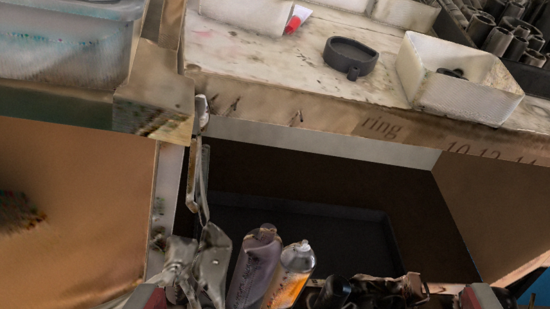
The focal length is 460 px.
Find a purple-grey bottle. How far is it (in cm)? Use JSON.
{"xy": [268, 247], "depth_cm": 59.8}
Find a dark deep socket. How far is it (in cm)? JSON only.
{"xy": [483, 24], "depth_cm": 54.0}
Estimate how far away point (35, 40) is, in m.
0.299
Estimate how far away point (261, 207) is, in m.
0.854
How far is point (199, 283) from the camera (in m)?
0.494
